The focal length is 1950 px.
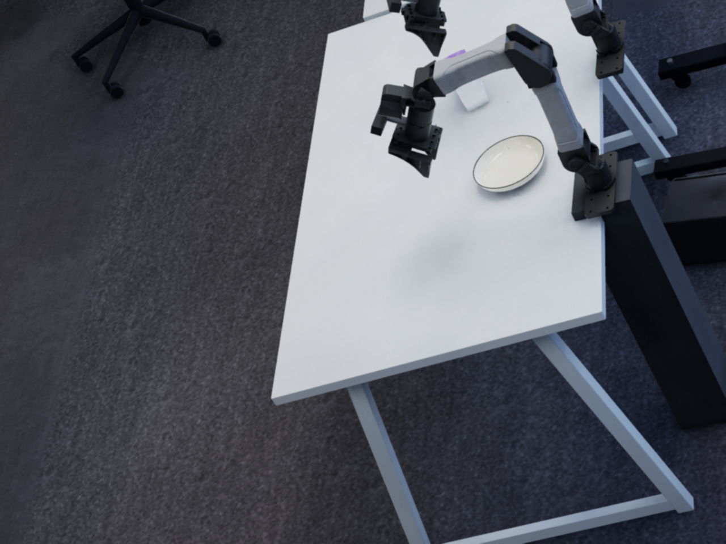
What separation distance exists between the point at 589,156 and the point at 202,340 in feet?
6.50

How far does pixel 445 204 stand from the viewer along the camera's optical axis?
4695mm

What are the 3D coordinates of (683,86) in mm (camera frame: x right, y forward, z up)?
(958, 5847, 554)

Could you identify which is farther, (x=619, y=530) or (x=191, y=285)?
(x=191, y=285)

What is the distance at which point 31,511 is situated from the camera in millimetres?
5784

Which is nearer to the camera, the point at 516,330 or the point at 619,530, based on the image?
the point at 516,330

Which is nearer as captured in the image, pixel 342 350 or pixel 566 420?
pixel 342 350

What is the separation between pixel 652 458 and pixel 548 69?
1.00 m

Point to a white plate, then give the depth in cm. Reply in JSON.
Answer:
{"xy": [501, 173], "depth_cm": 466.9}

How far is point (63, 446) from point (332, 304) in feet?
5.36

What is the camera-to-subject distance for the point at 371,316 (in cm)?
451.8

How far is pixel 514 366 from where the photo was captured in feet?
17.45

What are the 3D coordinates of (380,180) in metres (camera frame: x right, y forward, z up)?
(0.043, 4.880, 0.229)

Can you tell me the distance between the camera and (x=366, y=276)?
182.31 inches

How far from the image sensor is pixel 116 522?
5.58m

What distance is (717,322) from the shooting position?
5103 mm

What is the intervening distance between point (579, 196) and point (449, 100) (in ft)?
2.17

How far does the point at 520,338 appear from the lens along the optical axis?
14.005 ft
